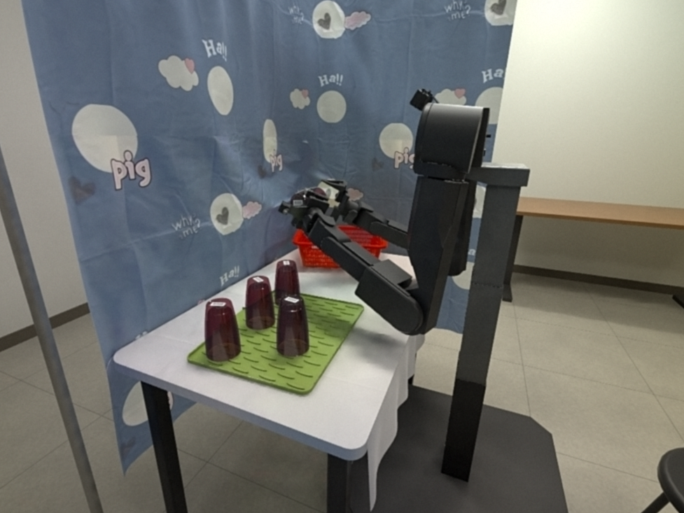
Between the purple drinking glass seen at x=225, y=332 and the spot at pixel x=626, y=490, the nearer to the camera turns out to be the purple drinking glass seen at x=225, y=332.
Measured in 3D, the distance from the spot at pixel x=80, y=503 to the purple drinking glass seen at x=225, y=332 is 105cm.
The depth at the spot at pixel x=80, y=503 is 120cm.
